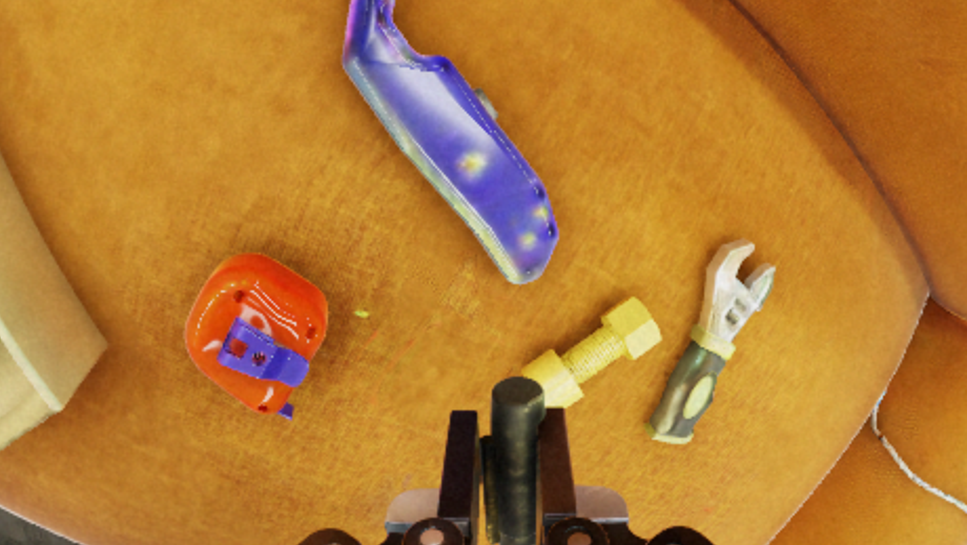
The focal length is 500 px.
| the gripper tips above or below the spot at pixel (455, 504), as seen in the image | Above. |
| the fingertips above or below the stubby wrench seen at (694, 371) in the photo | Below. |
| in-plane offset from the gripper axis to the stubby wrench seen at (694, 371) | Right 10 centimetres and down 6 centimetres. |
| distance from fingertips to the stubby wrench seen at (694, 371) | 17 centimetres. |
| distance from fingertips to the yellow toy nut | 12 centimetres. |
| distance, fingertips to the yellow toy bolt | 11 centimetres. |
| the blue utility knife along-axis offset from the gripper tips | 8 centimetres. |
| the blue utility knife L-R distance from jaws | Left 3 centimetres. |
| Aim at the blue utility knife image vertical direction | Up. |
